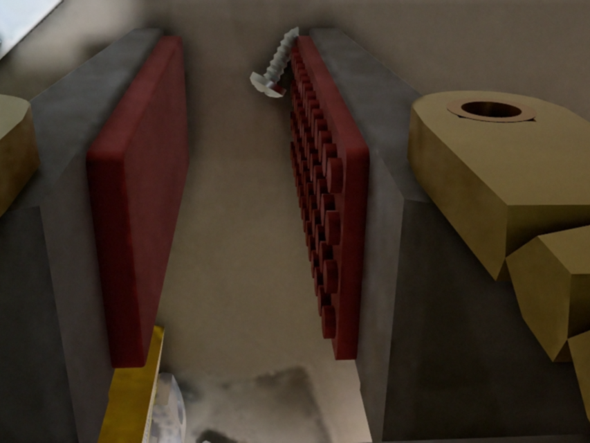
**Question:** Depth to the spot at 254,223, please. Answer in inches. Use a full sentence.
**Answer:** The spot at 254,223 lies at roughly 4.8 inches from the camera.

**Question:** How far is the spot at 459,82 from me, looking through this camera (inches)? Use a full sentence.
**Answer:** Relative to the camera, the spot at 459,82 sits at a depth of 4.4 inches.

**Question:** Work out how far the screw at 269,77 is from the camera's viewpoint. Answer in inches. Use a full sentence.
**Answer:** In camera coordinates, the screw at 269,77 has a depth of 4.1 inches.

